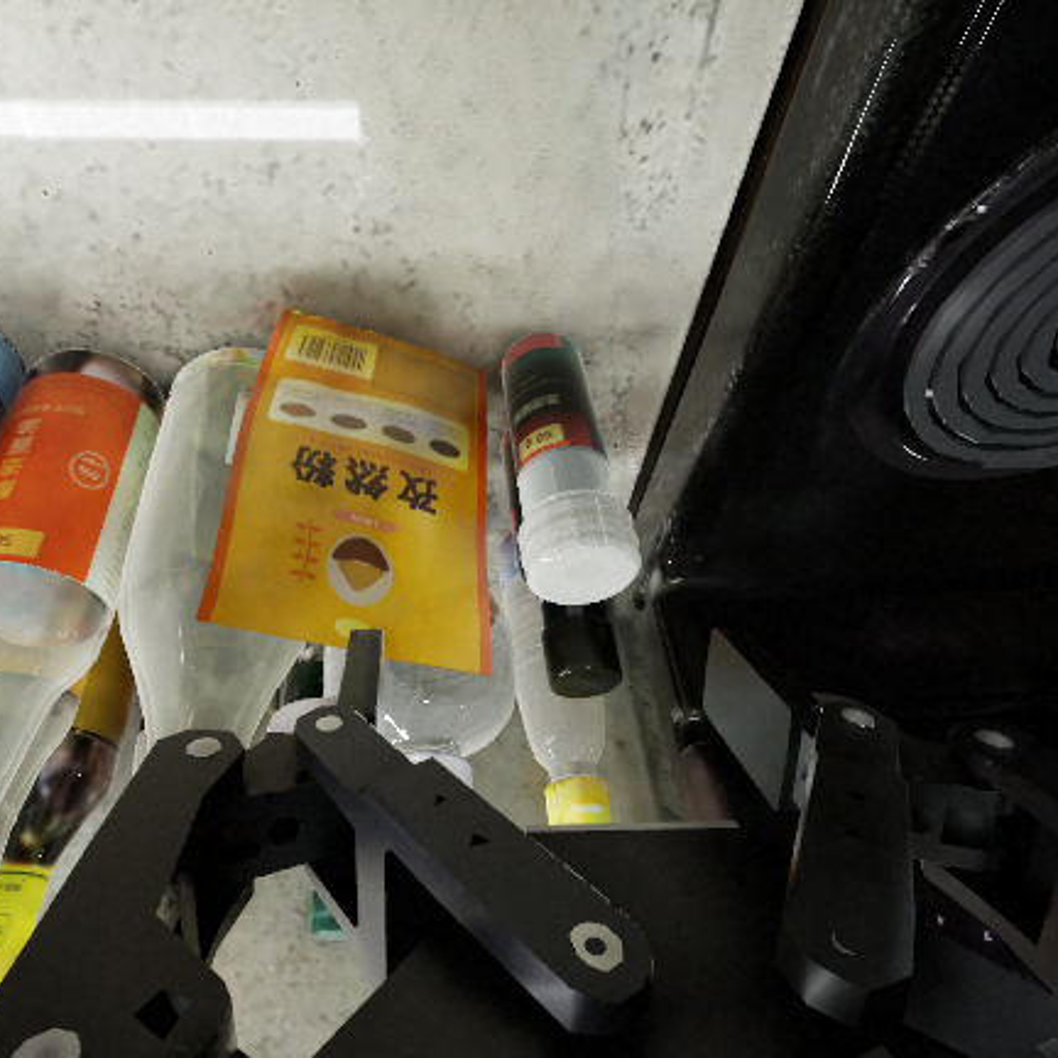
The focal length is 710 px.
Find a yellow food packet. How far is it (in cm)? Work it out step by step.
Pixel: (368, 493)
Endpoints: (233, 462), (487, 514)
Apparent size = √((487 - 233)² + (514 - 462)²) = 259 px
Real size ≈ 11.6 cm
Distance from the camera = focal length · real size / apparent size = 710 · 11.6 / 259 = 31.8 cm
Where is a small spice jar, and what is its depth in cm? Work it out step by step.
Pixel: (569, 449)
Endpoints: (509, 428), (594, 412)
Apparent size = √((594 - 509)² + (428 - 412)²) = 86 px
Real size ≈ 4.0 cm
Distance from the camera = focal length · real size / apparent size = 710 · 4.0 / 86 = 33.0 cm
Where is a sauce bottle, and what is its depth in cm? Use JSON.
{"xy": [37, 591], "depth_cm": 27.4}
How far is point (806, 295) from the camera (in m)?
0.287
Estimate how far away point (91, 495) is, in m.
0.309
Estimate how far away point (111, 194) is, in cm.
29.7
